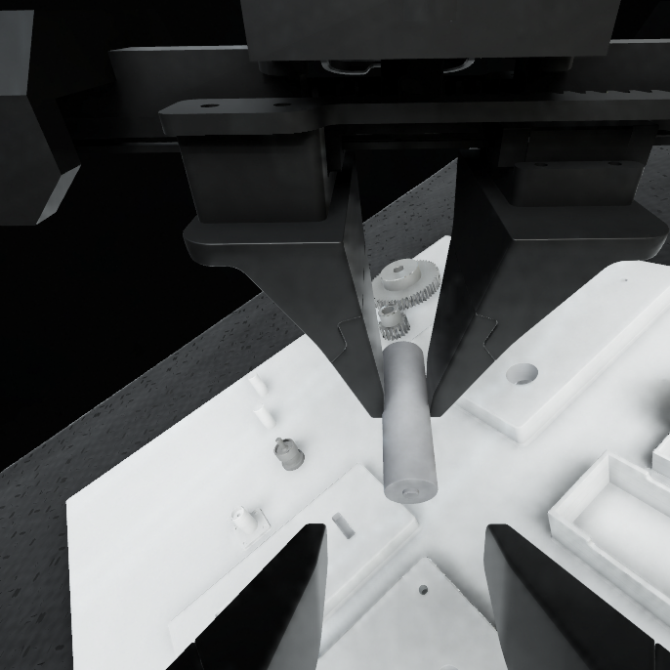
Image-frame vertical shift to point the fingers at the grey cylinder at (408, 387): up
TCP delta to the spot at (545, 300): 3 cm to the right, 5 cm up, 1 cm forward
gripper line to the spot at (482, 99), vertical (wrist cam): 8 cm up
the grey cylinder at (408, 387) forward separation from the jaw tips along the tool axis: 5 cm
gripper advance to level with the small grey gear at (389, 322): 24 cm
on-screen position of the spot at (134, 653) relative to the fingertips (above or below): below
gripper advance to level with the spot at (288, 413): 21 cm
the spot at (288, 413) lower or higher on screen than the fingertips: higher
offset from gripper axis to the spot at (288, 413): 7 cm to the left, 6 cm down
